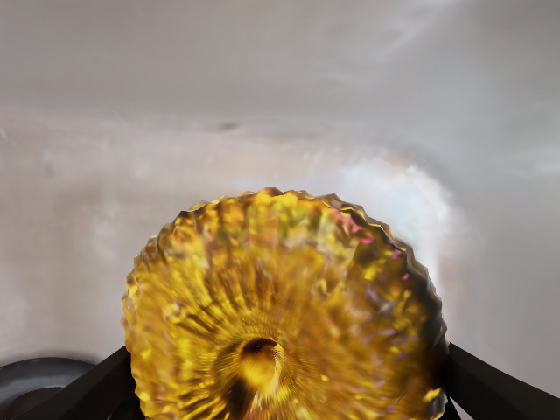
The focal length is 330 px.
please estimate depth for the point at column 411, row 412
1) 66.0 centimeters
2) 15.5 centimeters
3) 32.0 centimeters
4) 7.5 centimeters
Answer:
4) 7.5 centimeters
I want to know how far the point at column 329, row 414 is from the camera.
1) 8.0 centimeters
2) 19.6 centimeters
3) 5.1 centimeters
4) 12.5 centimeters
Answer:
1) 8.0 centimeters
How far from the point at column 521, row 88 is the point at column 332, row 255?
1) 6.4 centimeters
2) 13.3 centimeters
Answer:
1) 6.4 centimeters
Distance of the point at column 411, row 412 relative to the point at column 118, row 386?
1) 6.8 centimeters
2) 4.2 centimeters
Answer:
1) 6.8 centimeters
